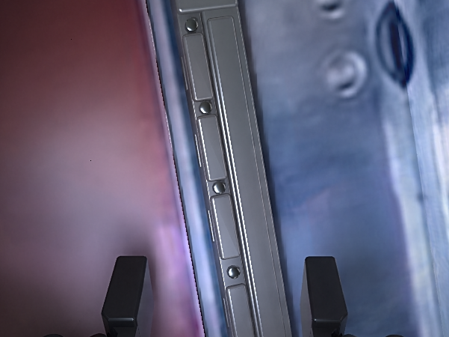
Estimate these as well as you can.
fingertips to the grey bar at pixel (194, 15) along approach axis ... 6 centimeters
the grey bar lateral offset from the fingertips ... 1 centimeter left
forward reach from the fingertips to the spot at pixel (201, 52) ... 5 centimeters
